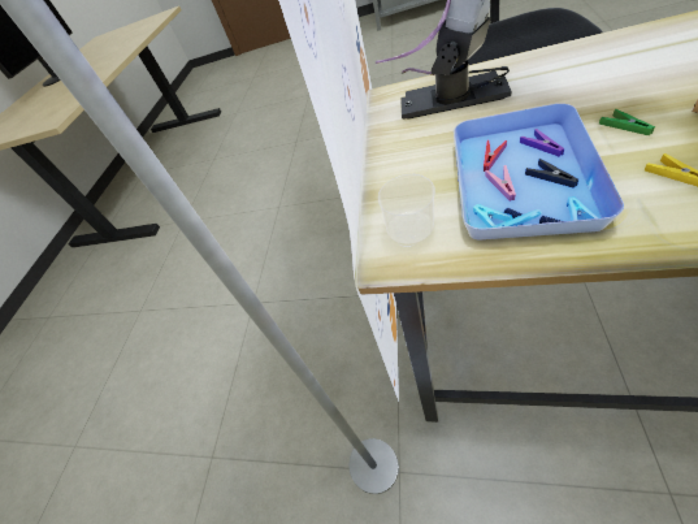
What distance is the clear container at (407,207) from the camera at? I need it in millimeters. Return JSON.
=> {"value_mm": 627}
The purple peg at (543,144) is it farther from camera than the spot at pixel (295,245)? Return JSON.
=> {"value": false}
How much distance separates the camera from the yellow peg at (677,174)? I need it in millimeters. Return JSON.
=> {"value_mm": 549}
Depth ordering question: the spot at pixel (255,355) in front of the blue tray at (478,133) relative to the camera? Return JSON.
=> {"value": false}
